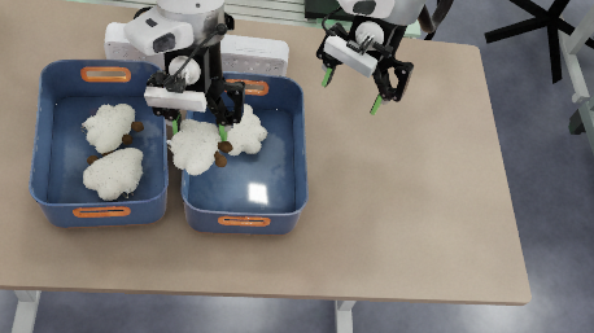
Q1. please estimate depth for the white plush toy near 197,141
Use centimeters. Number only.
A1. 91.6

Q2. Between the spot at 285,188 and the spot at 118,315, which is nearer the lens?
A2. spot at 285,188

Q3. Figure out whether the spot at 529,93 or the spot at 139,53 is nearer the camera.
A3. spot at 139,53

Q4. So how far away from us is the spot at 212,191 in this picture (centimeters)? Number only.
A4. 105.5

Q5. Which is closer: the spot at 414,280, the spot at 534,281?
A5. spot at 414,280

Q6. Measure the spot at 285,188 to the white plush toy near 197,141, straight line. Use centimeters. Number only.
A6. 22.0

